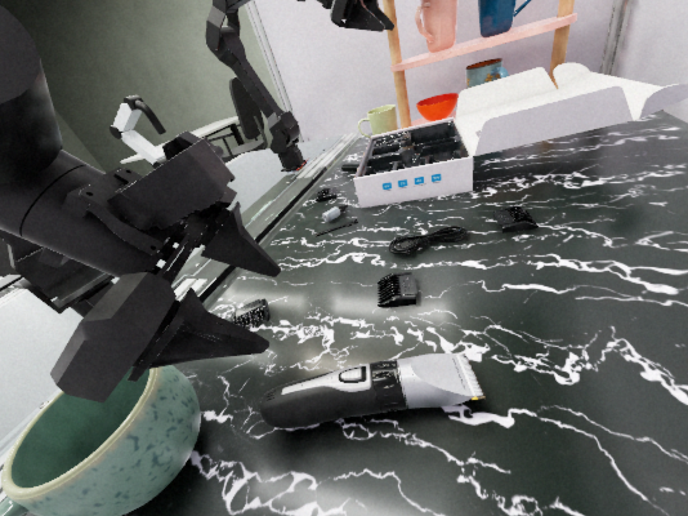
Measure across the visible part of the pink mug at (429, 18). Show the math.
Real span ≈ 10.4 cm
Endpoints: (414, 18), (457, 18)
Span in the image = 457 - 414 = 43 px
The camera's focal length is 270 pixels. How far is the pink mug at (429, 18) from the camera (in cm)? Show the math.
Depth = focal length * real span / span in the image = 270 * 10.4 / 43 = 65.3 cm
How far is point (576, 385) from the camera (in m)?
0.21
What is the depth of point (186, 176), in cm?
15.4
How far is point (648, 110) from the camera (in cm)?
37.1
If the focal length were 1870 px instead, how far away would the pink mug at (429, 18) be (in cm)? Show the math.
Depth = focal length * real span / span in the image = 1870 * 10.4 / 43 = 452.3 cm
